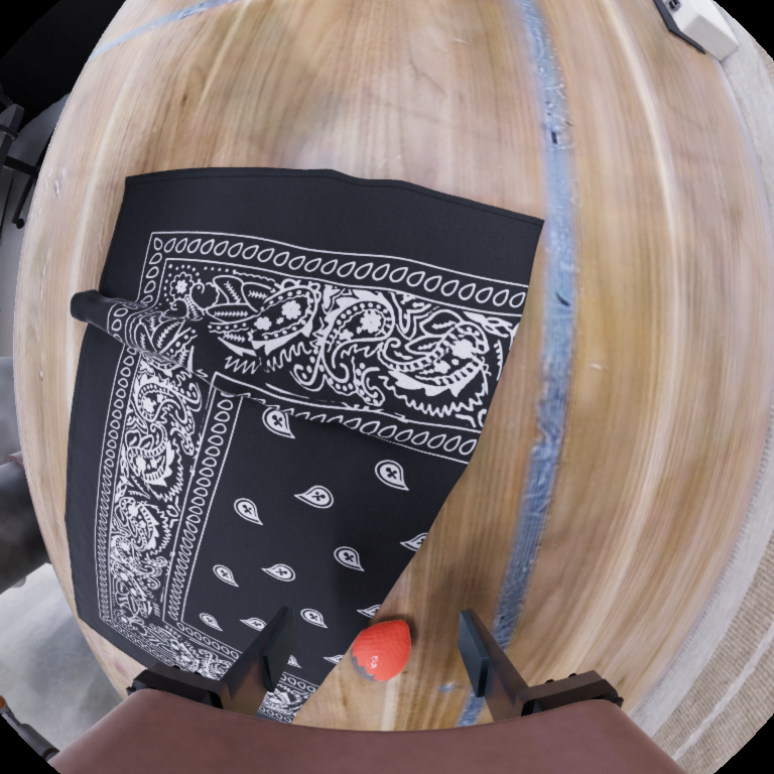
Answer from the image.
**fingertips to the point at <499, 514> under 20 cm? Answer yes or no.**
Yes

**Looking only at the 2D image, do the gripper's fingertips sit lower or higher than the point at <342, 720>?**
The gripper's fingertips are higher in the 2D image.

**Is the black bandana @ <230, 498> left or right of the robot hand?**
Left, no doubt.

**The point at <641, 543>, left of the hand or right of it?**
Right, that's it.

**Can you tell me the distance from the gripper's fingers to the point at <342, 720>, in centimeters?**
24.1 cm from the fingertips.

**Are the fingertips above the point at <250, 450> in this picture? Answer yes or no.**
No.

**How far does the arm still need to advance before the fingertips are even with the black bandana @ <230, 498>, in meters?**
About 0.057 m.

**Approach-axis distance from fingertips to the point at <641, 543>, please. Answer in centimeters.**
Approx. 6.2 cm.

